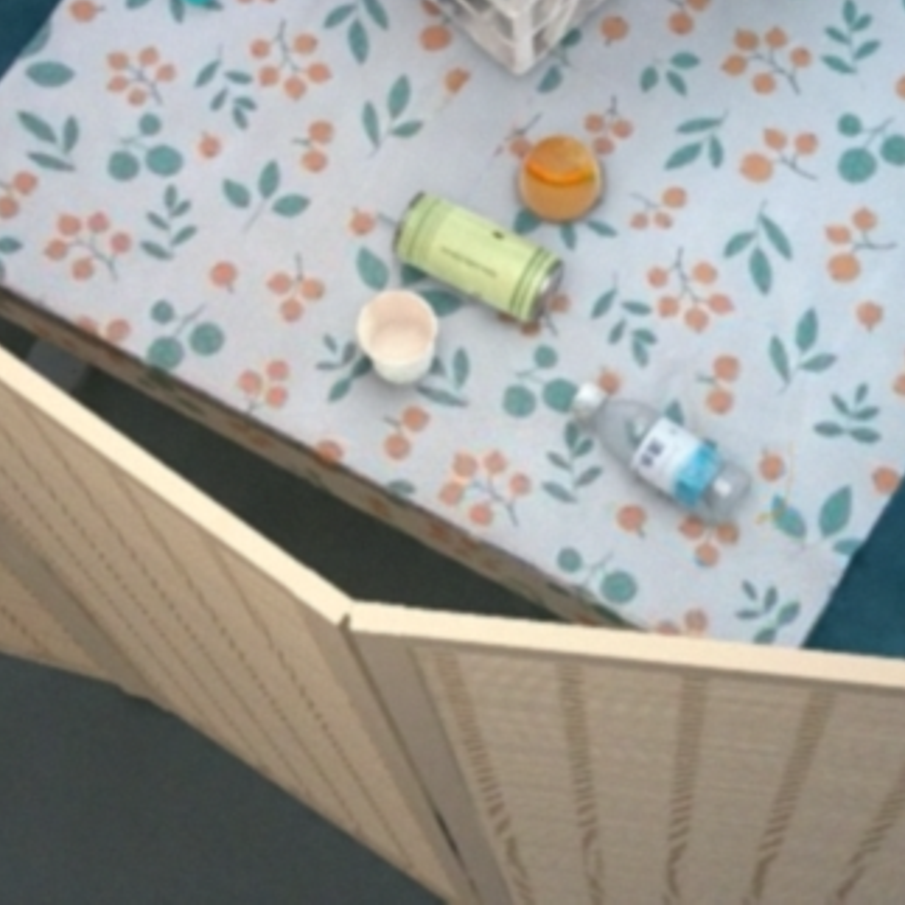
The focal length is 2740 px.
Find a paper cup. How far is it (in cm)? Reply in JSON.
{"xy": [385, 323], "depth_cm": 245.8}
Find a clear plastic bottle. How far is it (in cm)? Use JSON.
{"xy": [623, 435], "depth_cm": 236.8}
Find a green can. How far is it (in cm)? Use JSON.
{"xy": [463, 239], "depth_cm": 242.3}
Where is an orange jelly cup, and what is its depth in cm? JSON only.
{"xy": [558, 161], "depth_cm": 244.7}
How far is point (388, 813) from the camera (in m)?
2.481
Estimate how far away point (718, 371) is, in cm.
243.3
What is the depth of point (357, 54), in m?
2.562
